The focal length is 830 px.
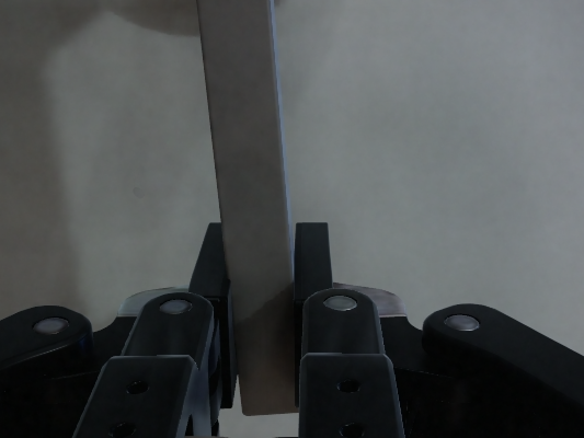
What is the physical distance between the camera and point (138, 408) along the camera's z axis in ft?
0.316

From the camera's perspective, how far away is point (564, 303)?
0.220m

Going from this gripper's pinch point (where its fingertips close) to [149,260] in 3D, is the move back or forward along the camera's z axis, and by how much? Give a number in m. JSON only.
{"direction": "forward", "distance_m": 0.039}

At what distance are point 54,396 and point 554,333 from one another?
14.7 centimetres

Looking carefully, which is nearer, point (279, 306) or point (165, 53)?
point (279, 306)

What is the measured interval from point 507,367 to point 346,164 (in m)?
0.101

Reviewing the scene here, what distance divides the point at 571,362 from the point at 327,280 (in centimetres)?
4.6

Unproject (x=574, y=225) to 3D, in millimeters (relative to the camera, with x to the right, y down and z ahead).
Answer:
(73, 2, 212)

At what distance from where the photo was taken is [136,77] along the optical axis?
19.9cm

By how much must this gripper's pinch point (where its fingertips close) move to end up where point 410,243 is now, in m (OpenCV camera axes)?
(0.035, -0.004, 0.038)

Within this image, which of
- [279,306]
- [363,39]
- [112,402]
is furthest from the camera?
[363,39]

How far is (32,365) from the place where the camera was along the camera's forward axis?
0.388 ft

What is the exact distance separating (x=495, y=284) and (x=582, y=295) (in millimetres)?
24

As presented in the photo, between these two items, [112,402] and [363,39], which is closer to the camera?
[112,402]

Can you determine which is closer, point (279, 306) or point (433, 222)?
point (279, 306)

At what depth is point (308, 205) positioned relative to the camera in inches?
8.28

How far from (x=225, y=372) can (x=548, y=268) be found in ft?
0.359

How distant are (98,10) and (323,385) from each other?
126 mm

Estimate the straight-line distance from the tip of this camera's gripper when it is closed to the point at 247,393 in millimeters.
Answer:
32

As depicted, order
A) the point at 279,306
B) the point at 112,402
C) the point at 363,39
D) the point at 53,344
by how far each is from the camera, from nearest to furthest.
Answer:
the point at 112,402 < the point at 53,344 < the point at 279,306 < the point at 363,39

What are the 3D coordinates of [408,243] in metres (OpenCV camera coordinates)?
(0.030, 0.006, 0.214)

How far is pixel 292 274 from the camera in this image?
14.5 centimetres

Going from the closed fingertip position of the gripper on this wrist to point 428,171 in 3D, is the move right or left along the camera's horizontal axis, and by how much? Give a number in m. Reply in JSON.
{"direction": "right", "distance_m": 0.039}

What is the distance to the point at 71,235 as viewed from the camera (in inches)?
8.38

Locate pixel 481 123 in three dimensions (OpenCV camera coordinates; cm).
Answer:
(4.7, -2.4, 20.3)

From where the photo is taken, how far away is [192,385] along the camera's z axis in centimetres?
10.6

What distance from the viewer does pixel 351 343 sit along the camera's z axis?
11.8cm
